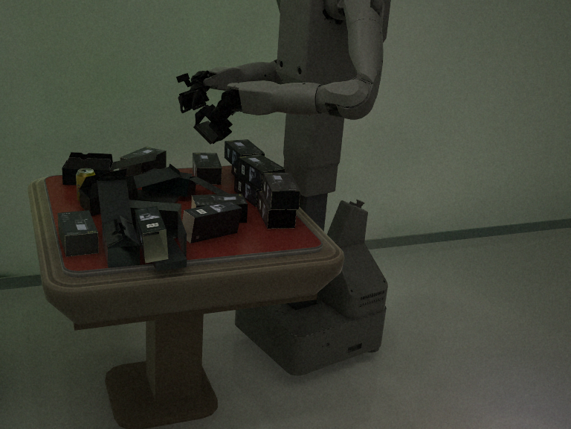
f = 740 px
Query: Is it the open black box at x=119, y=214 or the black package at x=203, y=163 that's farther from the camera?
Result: black package
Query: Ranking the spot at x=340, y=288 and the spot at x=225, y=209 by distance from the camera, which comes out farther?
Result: spot at x=340, y=288
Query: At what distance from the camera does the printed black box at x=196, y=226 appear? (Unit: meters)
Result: 2.35
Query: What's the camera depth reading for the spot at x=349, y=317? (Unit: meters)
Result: 3.10
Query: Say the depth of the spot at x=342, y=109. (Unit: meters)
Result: 2.32
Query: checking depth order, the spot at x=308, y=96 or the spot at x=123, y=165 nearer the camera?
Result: spot at x=308, y=96
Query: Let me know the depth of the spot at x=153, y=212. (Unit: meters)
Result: 2.28
